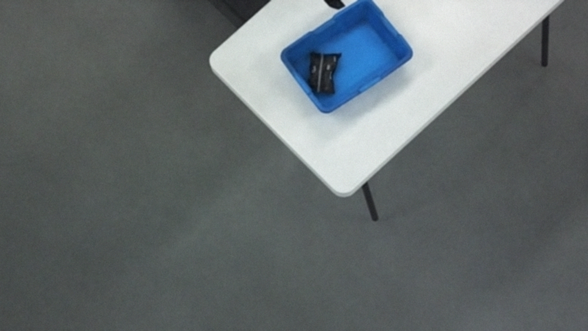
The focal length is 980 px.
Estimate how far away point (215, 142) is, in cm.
364.2
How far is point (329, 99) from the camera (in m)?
2.831
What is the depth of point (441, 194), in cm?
351.5
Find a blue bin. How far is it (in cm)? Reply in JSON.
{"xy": [375, 35], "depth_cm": 288.9}
